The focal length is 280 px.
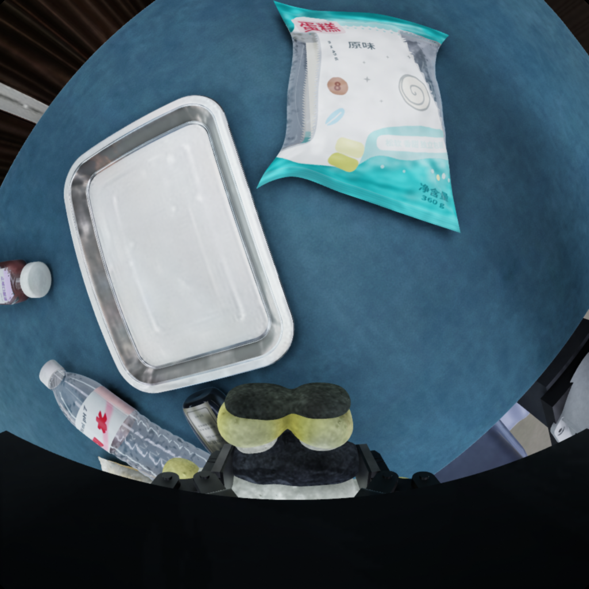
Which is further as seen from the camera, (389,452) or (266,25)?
(389,452)

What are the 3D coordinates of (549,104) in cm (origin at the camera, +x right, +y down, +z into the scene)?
(33.9, -25.2, 20.7)

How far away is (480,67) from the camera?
206 millimetres

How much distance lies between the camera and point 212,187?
9.27 inches

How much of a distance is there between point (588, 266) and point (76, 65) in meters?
1.181

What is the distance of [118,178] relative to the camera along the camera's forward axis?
0.233 meters

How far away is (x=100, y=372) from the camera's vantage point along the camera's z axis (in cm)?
27.1

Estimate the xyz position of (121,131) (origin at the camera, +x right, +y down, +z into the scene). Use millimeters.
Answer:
(-166, -157, 207)

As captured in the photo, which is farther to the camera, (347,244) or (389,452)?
(389,452)

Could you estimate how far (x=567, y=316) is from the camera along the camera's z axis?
0.835ft

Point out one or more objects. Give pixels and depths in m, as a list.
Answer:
- metal tray [158,295]: 0.253 m
- clear water bottle [79,400]: 0.221 m

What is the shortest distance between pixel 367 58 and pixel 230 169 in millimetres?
150

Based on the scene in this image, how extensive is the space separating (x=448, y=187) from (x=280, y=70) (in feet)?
0.630

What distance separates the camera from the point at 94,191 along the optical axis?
0.770 feet

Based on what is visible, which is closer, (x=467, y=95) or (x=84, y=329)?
(x=467, y=95)

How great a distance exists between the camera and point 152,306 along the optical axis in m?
0.255

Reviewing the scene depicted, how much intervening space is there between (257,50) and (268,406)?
1.022ft

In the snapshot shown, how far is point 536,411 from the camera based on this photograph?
0.339m
